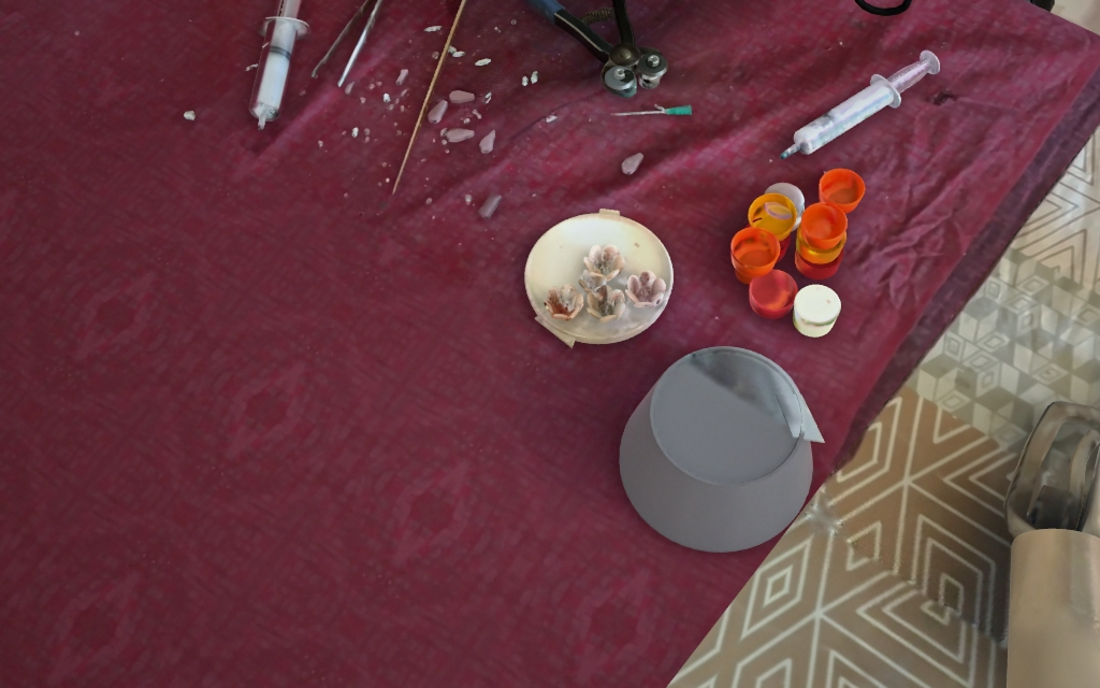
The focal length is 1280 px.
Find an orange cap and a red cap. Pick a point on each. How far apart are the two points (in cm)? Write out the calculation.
Orange cap: pixel (834, 223), depth: about 80.9 cm
Red cap: pixel (777, 296), depth: about 81.8 cm
Gap in the image plane: about 5.7 cm
Depth gap = 81.8 - 80.9 = 0.9 cm
Total distance = sqrt(gap in the image plane^2 + depth gap^2) = sqrt(5.7^2 + 0.9^2) = 5.8 cm
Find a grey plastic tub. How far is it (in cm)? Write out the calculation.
Position in the image: (693, 449)
Opposite edges: (660, 534), (786, 372)
Size in the image = sqrt((786 - 660)^2 + (534 - 372)^2) = 205 px
Actual size: about 12.0 cm
Depth = focal length * actual size / size in the image = 1280 * 12.0 / 205 = 74.9 cm
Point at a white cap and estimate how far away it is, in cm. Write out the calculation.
Position in the image: (813, 310)
Opposite edges: (802, 334), (826, 287)
Size in the image = sqrt((826 - 802)^2 + (334 - 287)^2) = 53 px
Actual size: about 3.3 cm
Depth = focal length * actual size / size in the image = 1280 * 3.3 / 53 = 79.7 cm
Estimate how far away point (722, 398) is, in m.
0.742
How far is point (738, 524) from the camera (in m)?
0.727
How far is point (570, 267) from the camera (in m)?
0.834
